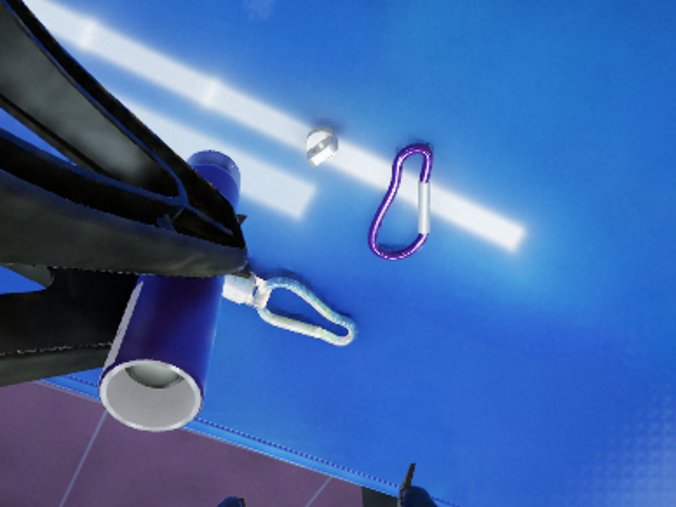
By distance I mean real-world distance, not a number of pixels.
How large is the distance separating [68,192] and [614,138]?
0.639 ft

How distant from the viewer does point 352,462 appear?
0.305 meters

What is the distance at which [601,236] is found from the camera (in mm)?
237

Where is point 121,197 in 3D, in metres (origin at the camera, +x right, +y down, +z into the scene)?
(-0.026, -0.007, 0.074)

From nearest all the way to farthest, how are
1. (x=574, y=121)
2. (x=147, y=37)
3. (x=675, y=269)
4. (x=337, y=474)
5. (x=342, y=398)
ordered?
(x=147, y=37) < (x=574, y=121) < (x=675, y=269) < (x=342, y=398) < (x=337, y=474)

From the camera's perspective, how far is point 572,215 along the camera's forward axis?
231mm

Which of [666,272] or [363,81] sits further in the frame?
[666,272]

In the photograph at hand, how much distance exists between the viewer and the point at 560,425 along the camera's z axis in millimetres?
295

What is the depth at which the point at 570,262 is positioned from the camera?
0.243 meters

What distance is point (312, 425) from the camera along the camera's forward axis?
28.9 centimetres

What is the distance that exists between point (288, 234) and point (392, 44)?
0.253ft

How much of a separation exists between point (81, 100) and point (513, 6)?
14.9 cm

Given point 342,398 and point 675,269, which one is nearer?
point 675,269

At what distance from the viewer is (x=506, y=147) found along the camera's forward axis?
215 mm

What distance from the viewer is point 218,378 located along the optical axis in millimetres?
270

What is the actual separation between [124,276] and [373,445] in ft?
0.735

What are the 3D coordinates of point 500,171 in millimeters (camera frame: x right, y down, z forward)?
(57, -29, 220)

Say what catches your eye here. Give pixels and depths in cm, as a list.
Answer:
- silver end cap [321, 145]: 20.6 cm
- purple carabiner clip [422, 225]: 22.7 cm
